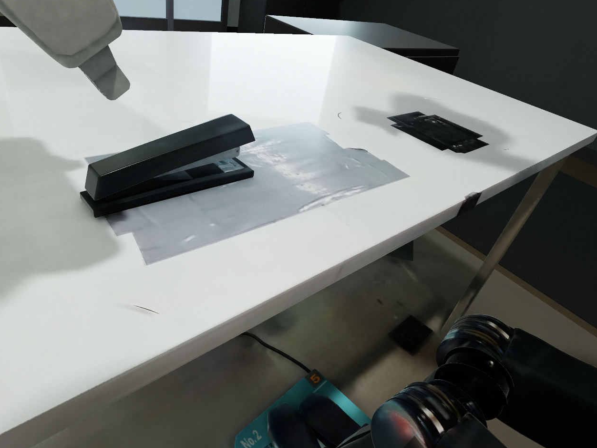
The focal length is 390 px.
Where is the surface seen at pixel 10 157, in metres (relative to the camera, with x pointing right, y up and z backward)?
(-0.281, 0.065, -0.380)

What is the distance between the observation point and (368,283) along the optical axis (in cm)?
144.6

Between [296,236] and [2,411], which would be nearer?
[2,411]

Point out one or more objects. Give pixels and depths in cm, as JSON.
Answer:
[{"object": "black stapler", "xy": [180, 174], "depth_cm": 38.8}]

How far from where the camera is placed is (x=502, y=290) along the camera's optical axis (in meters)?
1.555

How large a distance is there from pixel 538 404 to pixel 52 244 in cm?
62.0

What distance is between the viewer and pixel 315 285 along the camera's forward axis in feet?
1.096

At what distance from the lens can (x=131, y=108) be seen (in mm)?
522

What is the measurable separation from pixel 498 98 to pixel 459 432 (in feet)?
2.634

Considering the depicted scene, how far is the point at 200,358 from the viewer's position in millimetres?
1074

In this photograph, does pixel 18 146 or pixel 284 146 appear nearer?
pixel 18 146

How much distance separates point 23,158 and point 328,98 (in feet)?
1.611

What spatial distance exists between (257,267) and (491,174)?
0.408 meters

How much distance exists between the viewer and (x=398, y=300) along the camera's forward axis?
1400mm

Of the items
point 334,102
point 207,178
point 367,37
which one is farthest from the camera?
point 367,37

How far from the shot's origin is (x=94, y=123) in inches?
18.42

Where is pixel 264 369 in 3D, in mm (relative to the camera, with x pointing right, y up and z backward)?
(-94, -403, -1080)

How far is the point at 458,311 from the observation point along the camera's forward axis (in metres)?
1.205
